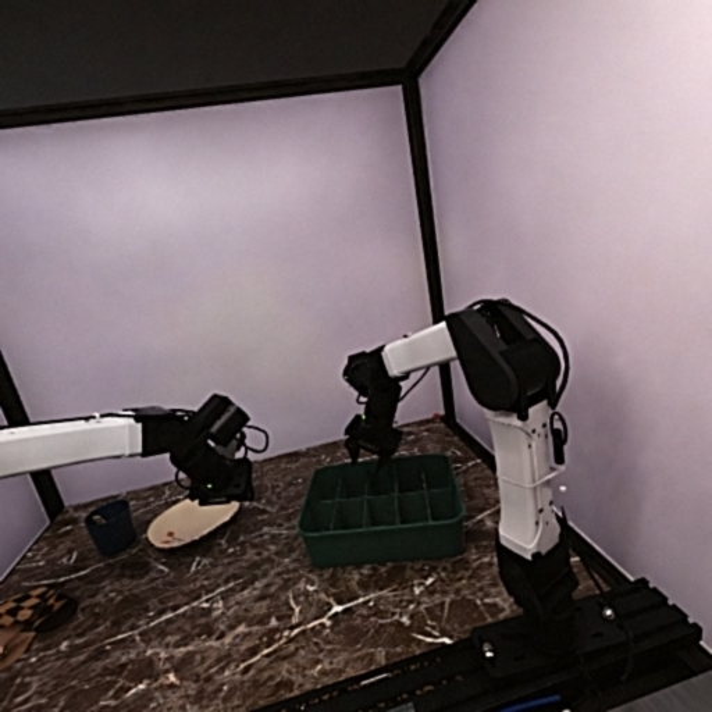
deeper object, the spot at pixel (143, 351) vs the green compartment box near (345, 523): The spot at pixel (143, 351)
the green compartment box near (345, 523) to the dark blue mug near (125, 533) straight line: 491 mm
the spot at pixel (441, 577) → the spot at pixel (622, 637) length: 255 mm
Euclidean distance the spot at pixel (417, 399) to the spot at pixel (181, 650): 866 mm
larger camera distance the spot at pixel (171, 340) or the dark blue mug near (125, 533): The spot at pixel (171, 340)
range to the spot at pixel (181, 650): 623 mm
